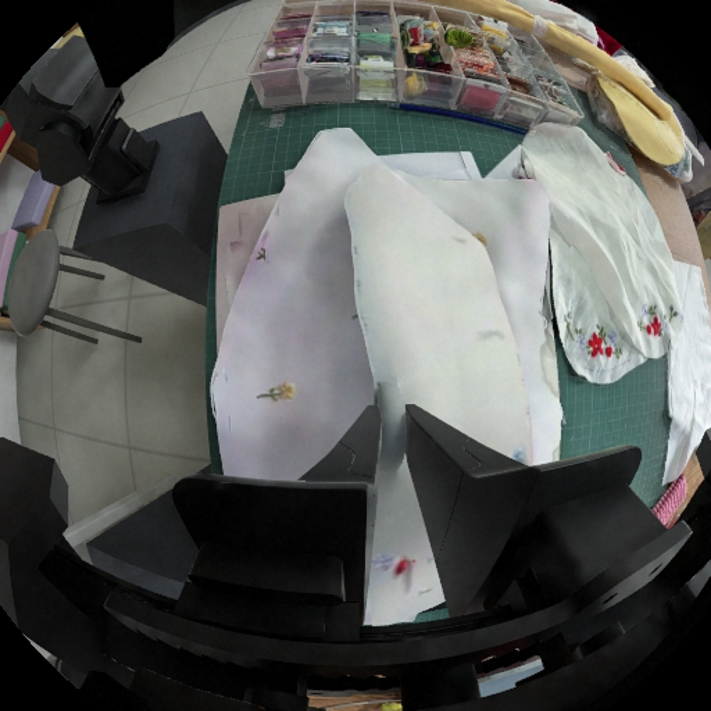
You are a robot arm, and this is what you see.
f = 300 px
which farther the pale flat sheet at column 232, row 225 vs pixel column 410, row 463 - the pale flat sheet at column 232, row 225
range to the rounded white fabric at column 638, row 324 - 186 mm
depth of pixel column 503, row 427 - 161 mm
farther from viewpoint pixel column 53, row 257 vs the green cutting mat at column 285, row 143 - pixel column 53, row 257
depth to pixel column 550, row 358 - 184 mm
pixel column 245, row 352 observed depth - 182 mm
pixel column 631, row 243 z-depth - 185 mm
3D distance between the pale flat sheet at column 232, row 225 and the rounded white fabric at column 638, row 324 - 352 mm
